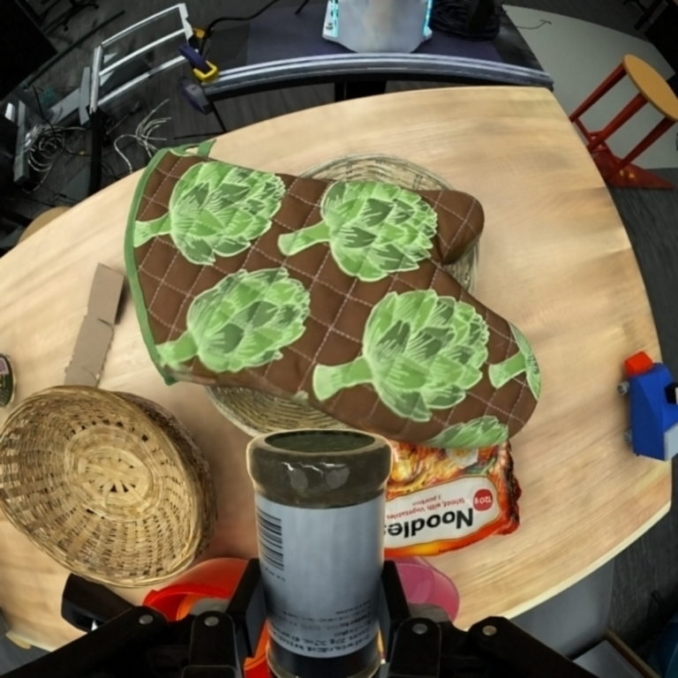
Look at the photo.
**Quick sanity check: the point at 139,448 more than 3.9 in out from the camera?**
Yep.

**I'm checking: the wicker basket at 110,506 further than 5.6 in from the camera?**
Yep.

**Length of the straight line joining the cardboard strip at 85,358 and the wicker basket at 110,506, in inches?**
5.7

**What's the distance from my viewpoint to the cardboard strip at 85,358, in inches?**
10.7

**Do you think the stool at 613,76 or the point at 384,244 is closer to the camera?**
point at 384,244

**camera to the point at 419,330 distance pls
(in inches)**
7.6

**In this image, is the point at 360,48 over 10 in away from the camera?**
Yep.

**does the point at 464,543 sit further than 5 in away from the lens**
Yep.

